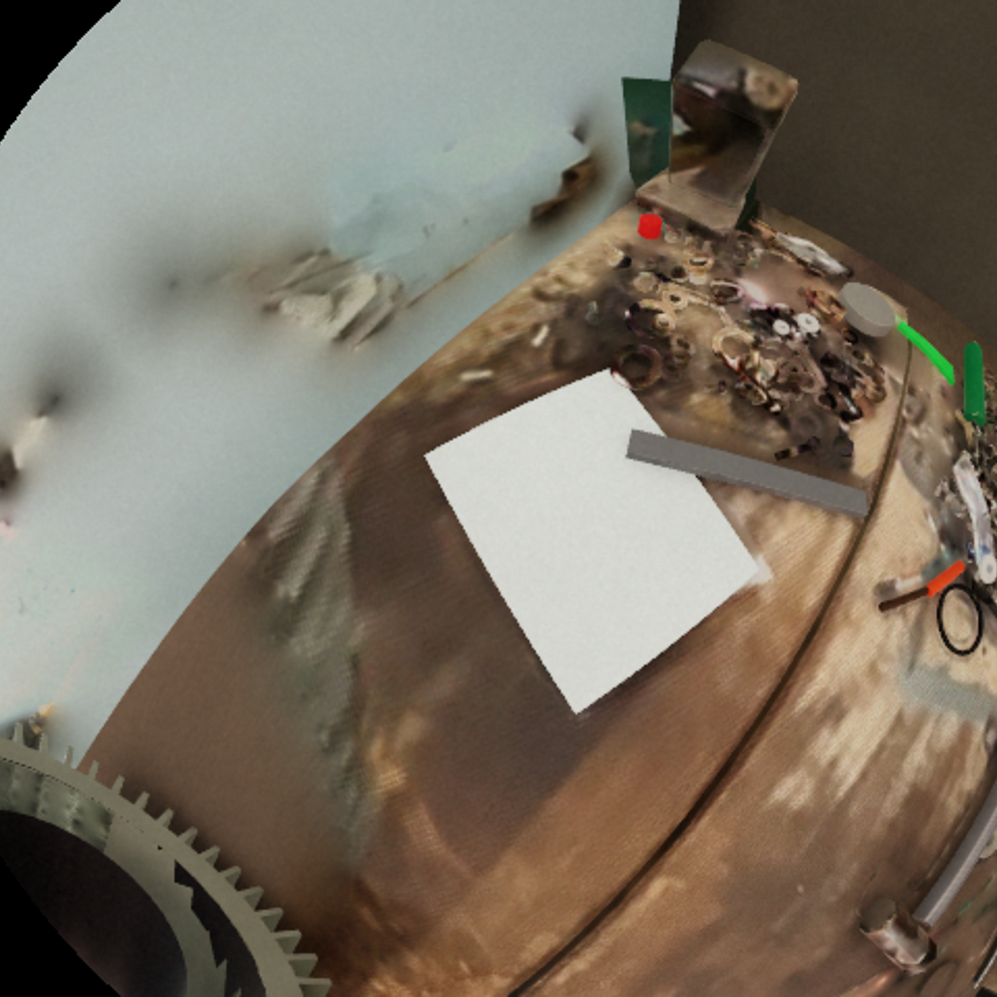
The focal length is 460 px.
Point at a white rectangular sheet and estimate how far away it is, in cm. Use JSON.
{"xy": [611, 593], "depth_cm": 26.1}
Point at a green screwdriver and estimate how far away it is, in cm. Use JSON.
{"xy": [973, 414], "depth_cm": 29.7}
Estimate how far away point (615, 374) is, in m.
0.328
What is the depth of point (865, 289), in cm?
37.2
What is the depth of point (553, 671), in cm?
24.5
